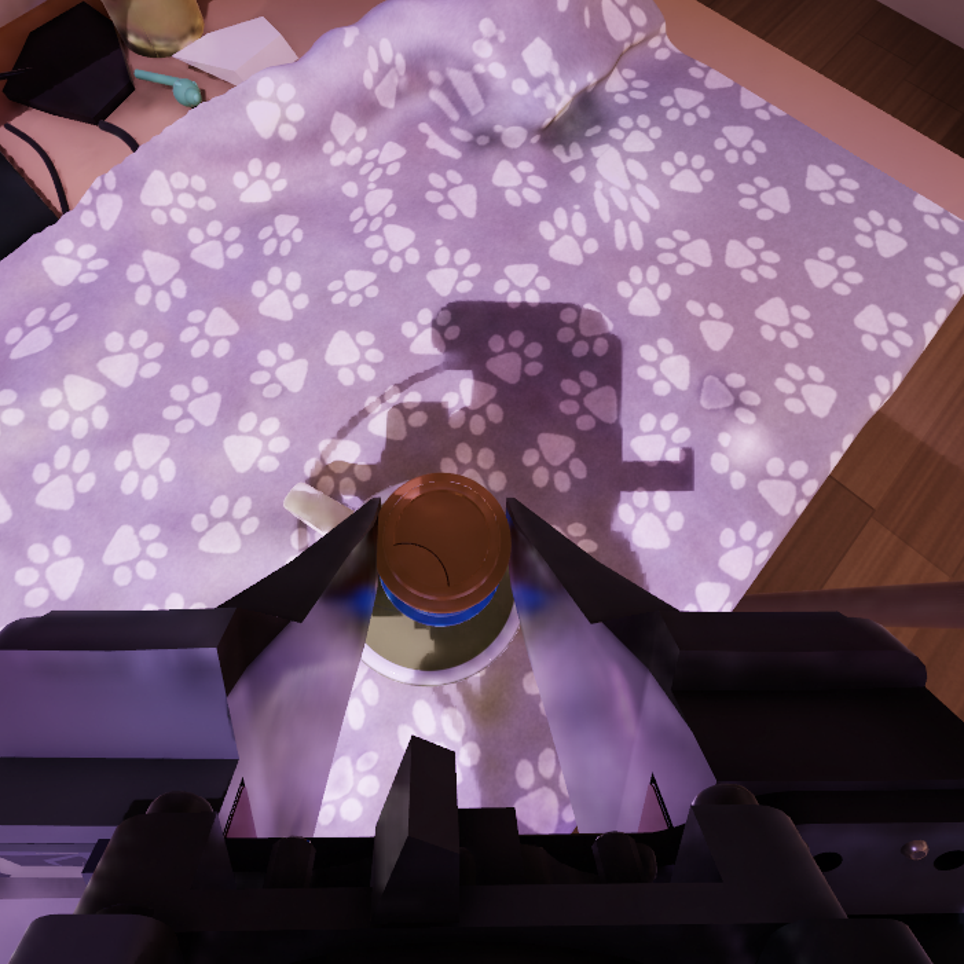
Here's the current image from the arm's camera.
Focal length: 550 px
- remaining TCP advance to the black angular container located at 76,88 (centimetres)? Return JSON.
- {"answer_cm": 33.8}
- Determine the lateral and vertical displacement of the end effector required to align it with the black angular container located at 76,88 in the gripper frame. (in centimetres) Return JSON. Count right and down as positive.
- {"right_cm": -25.4, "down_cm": -14.6}
